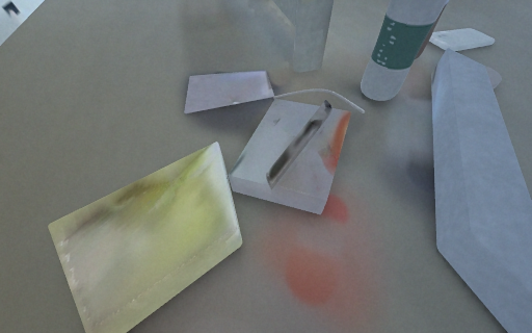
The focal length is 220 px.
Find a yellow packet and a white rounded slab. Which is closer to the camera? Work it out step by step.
Yellow packet: pixel (112, 265), depth ≈ 18.0 cm
White rounded slab: pixel (444, 37), depth ≈ 47.0 cm
Depths: 18.0 < 47.0
Answer: yellow packet
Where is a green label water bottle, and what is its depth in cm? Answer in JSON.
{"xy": [420, 18], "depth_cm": 26.1}
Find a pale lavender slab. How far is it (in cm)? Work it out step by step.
Location: (216, 92)
Endpoints: (187, 95), (268, 79)
Apparent size = √((268 - 187)² + (95 - 79)²) = 83 px
Physical size ≈ 15.2 cm
Depth = focal length · physical size / apparent size = 220 · 15.2 / 83 = 40.3 cm
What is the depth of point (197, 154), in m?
0.249
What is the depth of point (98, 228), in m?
0.200
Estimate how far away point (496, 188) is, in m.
0.206
